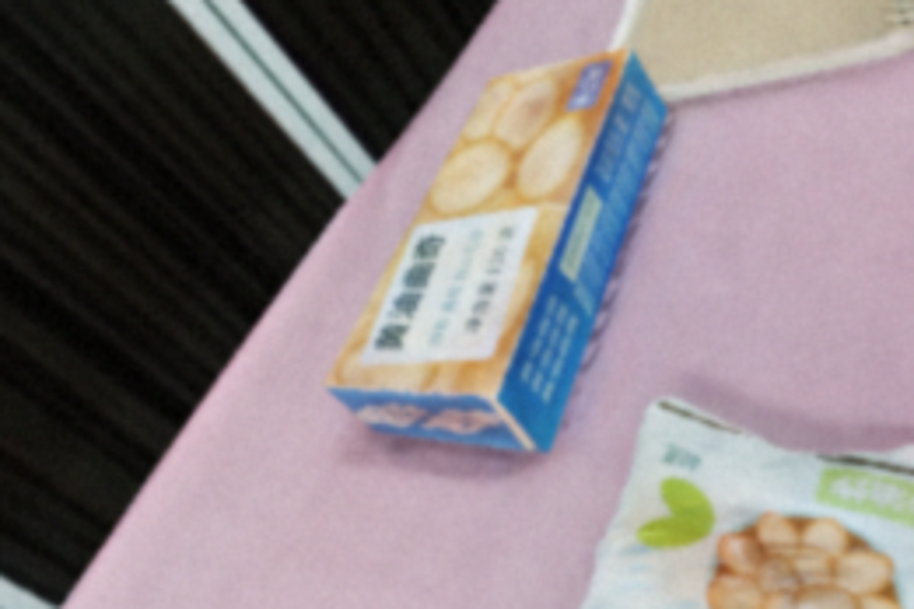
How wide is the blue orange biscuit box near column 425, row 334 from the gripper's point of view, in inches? 4 in
